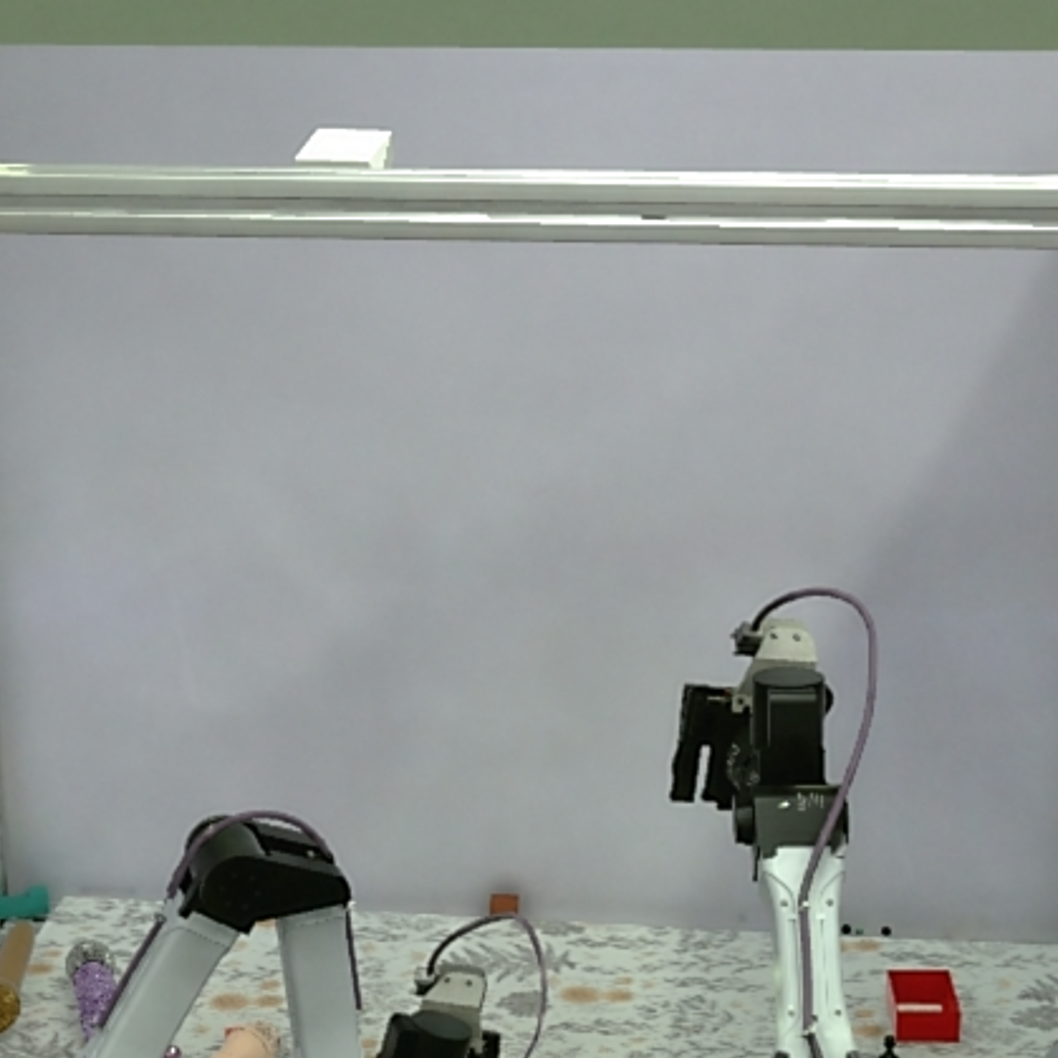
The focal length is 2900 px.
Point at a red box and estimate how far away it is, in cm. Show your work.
Pixel: (912, 1013)
Edges: (886, 1006), (958, 1006)
Apparent size = 958 - 886 = 72 px
Real size ≈ 7.5 cm
Depth = focal length × real size / apparent size = 2900 × 7.5 / 72 = 302.1 cm
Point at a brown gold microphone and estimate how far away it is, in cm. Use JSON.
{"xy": [3, 991], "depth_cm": 290.8}
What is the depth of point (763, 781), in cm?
224.0
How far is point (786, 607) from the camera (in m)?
3.051
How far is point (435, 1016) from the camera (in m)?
2.530
